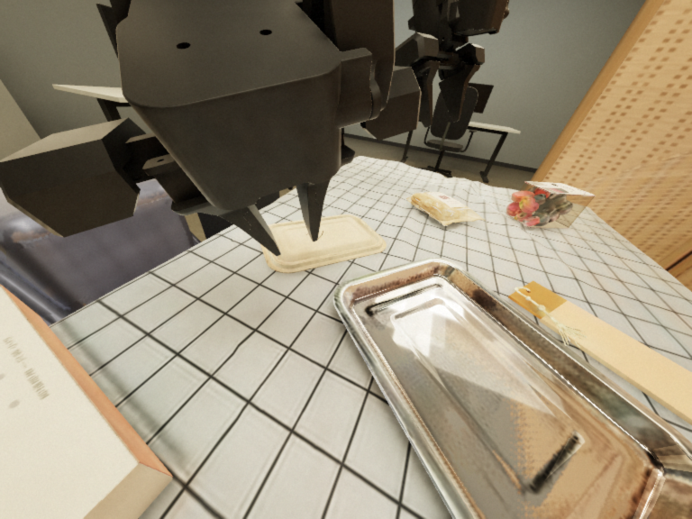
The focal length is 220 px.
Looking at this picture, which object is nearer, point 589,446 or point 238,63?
point 238,63

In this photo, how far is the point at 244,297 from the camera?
0.23 meters

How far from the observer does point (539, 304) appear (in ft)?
0.88

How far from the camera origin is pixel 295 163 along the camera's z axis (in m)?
0.06

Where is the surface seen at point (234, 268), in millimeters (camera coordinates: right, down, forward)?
(-138, 11, 268)

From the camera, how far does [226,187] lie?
61 millimetres

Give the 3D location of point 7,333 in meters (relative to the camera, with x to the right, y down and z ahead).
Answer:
(-0.215, 0.047, 0.137)

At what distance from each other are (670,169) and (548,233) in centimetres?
52.1

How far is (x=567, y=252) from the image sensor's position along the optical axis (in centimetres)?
38.9

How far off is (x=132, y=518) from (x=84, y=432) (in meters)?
0.05

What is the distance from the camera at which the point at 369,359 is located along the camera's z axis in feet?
0.57

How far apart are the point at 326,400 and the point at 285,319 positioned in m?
0.09

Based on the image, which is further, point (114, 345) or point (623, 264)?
point (623, 264)

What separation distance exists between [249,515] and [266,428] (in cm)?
3.9

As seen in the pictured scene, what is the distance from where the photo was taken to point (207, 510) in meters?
0.12

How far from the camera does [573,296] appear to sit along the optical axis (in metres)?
0.29

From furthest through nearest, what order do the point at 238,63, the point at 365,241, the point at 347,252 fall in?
the point at 365,241 → the point at 347,252 → the point at 238,63
